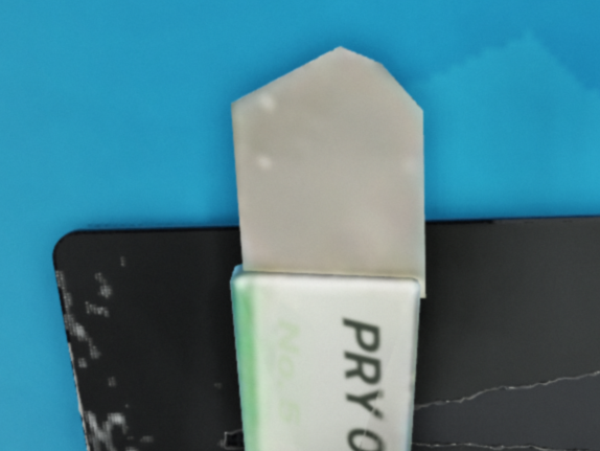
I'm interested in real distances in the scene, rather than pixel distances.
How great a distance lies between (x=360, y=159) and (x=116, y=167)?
0.04 m

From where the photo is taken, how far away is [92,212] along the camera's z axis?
0.359 ft

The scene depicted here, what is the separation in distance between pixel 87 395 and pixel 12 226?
0.092 feet

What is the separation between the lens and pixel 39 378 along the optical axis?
0.395ft

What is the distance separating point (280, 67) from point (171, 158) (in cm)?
2.0

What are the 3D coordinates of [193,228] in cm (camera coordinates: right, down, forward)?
(-1.5, 0.0, 10.7)

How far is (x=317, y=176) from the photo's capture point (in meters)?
0.09

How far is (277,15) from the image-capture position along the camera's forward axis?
0.10 metres

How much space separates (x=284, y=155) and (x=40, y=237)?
0.144 ft

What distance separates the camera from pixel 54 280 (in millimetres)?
114

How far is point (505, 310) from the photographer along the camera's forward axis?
11.1 centimetres

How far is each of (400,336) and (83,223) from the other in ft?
0.16

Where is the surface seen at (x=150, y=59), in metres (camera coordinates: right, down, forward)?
(-0.020, -0.022, 0.101)

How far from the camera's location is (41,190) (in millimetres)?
108

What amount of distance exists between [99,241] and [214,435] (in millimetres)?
36

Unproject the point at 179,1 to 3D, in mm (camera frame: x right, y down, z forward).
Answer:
(-15, -28, 98)

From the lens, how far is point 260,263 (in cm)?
9.3

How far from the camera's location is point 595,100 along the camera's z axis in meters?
0.10
